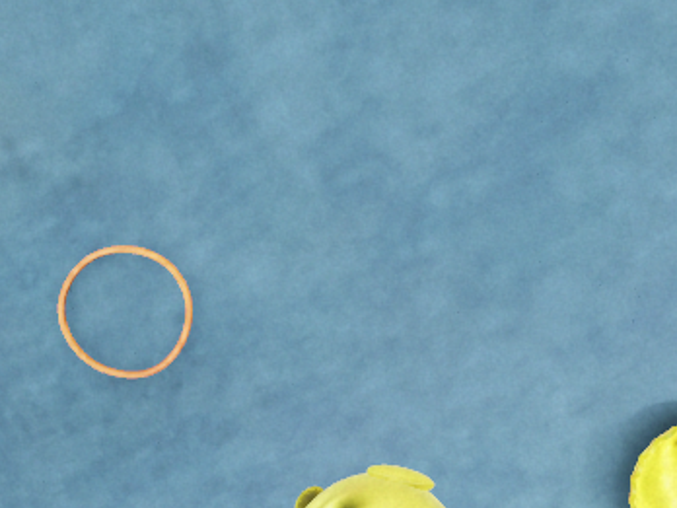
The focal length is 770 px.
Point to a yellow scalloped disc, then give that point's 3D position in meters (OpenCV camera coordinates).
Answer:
(676, 495), at (0.117, 0.084, 0.263)

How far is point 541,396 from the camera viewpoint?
26.3 centimetres

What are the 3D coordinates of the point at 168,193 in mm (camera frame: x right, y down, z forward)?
(-57, -20, 256)

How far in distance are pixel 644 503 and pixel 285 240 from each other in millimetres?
151

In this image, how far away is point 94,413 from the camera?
0.852 feet

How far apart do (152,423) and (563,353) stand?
0.143 m

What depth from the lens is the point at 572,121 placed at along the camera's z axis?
258 millimetres

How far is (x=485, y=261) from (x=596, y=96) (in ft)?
0.210

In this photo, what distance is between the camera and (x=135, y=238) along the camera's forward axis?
0.257 m

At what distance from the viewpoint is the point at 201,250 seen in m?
0.257

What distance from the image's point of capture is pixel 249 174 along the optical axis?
10.10 inches

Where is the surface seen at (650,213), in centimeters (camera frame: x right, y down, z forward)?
(10.3, -1.3, 26.0)

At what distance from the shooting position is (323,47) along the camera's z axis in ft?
0.836

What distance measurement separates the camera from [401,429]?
26.2 centimetres

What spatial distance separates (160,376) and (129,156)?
0.075m
